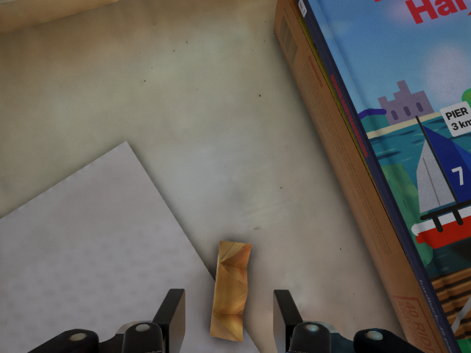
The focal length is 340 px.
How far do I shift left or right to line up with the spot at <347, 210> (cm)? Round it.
Right by 9 centimetres.

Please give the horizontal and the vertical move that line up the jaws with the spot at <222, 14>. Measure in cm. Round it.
Left by 1 centimetre / up by 20 centimetres.

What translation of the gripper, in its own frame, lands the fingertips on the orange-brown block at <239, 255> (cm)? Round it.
Right by 1 centimetre / up by 1 centimetre / forward by 7 centimetres.

